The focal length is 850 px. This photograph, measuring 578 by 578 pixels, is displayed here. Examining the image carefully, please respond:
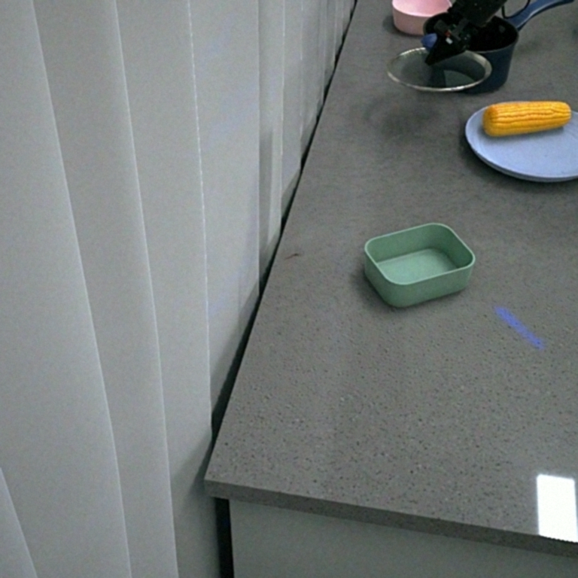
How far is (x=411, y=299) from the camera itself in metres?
1.097

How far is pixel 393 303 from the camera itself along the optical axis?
1101 mm

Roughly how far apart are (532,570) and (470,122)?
743mm

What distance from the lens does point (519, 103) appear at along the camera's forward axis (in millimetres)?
1386

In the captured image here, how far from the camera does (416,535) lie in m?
0.934

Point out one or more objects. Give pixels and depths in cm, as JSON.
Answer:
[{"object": "yellow corn", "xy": [533, 117], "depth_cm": 137.4}, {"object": "pale green box", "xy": [420, 249], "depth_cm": 118.5}, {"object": "glass pot lid", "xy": [414, 69], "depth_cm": 138.0}]

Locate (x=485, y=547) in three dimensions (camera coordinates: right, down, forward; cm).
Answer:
(21.3, 28.0, 92.4)

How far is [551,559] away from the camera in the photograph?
0.916m

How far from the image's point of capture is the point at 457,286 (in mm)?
1118

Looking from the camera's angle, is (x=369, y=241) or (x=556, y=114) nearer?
(x=369, y=241)

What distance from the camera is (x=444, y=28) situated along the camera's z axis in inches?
51.40

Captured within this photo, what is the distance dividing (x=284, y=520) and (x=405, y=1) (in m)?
1.179

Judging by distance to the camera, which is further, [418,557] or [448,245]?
[448,245]

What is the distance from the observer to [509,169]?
1.292m

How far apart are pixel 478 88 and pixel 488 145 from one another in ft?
0.587

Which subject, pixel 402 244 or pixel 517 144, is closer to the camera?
pixel 402 244

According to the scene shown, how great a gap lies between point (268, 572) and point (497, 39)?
1057 mm

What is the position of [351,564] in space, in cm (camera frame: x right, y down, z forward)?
(7.4, 32.3, 99.9)
